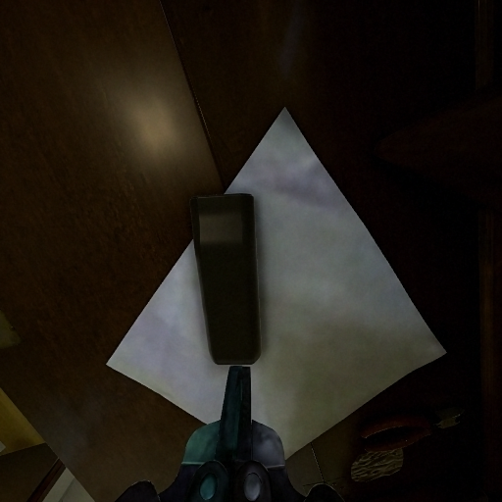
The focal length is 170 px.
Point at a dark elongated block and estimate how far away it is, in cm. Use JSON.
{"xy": [217, 244], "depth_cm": 13.6}
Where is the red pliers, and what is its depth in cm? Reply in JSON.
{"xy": [453, 418], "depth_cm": 20.5}
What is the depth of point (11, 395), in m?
0.21
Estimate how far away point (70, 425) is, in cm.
21.9
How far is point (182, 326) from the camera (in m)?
0.18
